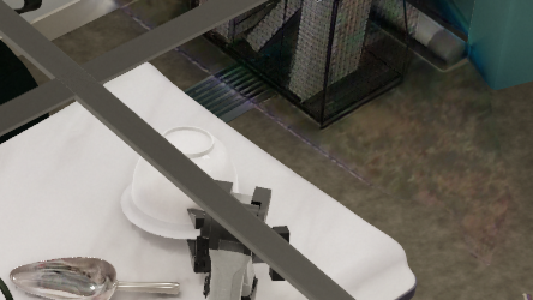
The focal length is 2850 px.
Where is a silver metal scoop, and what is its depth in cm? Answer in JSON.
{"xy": [89, 277], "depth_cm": 476.1}
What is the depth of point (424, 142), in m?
6.12
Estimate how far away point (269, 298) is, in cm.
477.1
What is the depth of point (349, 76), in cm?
625.2
